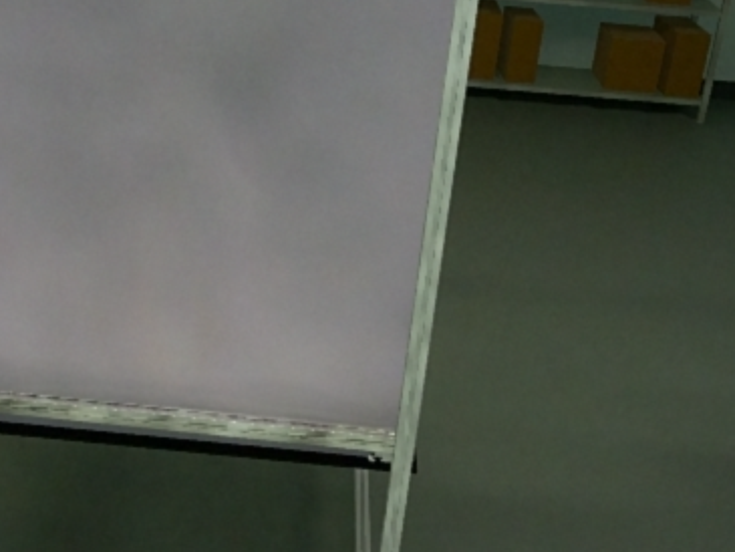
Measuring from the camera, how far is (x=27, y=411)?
6.937 feet

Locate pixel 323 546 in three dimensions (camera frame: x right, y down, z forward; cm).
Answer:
(-10.6, 64.5, 312.2)

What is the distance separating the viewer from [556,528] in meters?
3.313

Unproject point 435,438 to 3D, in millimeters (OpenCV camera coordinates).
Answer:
(187, 447, 3642)

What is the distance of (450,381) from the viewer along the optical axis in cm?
395.0

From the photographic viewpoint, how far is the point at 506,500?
11.157 feet

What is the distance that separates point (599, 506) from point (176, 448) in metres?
1.600

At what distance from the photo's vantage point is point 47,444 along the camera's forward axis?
3379mm

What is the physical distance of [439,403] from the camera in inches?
150.41

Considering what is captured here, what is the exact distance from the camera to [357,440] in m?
2.145

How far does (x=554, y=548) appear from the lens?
323.3 centimetres

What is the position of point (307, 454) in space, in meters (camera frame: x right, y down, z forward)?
(-0.101, 0.296, 2.176)

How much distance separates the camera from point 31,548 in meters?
2.972
